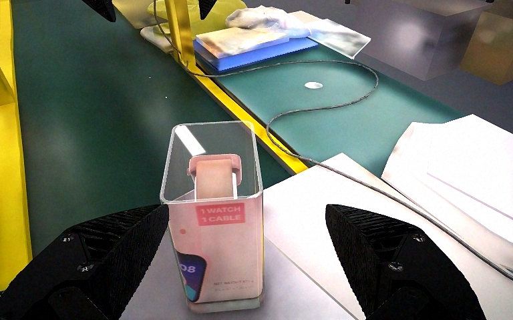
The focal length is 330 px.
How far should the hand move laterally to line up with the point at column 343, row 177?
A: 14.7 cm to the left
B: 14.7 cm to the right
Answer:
B
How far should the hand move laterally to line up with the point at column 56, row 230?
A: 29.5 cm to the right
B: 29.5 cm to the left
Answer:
B
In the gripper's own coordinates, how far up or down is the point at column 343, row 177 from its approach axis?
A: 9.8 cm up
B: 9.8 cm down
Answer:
B
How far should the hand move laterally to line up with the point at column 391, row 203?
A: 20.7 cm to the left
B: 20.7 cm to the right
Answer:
B
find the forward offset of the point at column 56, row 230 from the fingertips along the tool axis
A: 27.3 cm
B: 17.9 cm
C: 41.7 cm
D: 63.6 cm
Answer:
A
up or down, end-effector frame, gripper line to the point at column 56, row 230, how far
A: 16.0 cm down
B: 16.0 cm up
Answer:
A
